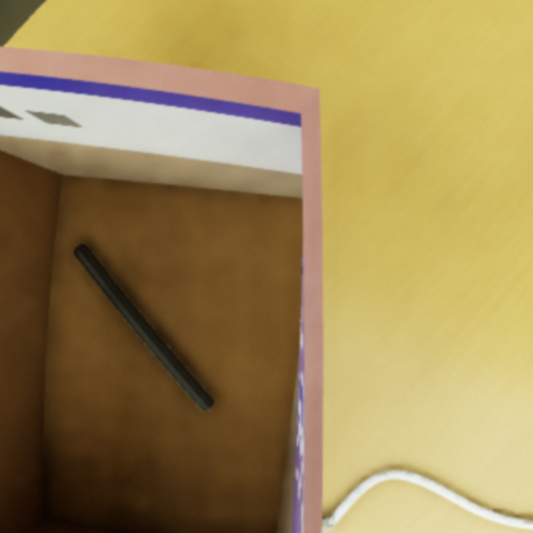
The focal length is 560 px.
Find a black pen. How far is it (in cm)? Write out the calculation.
Location: (179, 368)
Edges: (76, 246), (209, 408)
Apparent size = √((209 − 76)² + (408 − 246)²) = 210 px
True size ≈ 12.2 cm
Distance = focal length × true size / apparent size = 560 × 12.2 / 210 = 32.5 cm
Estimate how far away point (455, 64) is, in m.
0.334
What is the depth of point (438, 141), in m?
0.333
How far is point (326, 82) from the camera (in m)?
0.332
